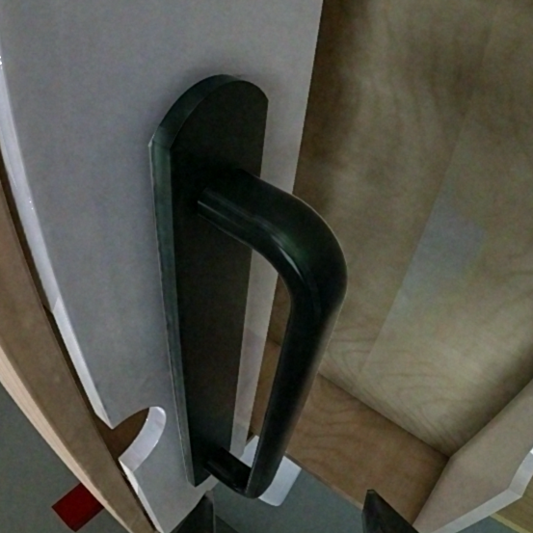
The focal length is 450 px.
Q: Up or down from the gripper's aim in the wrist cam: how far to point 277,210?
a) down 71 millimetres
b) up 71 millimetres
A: b) up 71 millimetres
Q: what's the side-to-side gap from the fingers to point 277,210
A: left 5 millimetres
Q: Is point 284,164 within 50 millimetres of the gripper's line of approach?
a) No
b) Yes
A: a) No
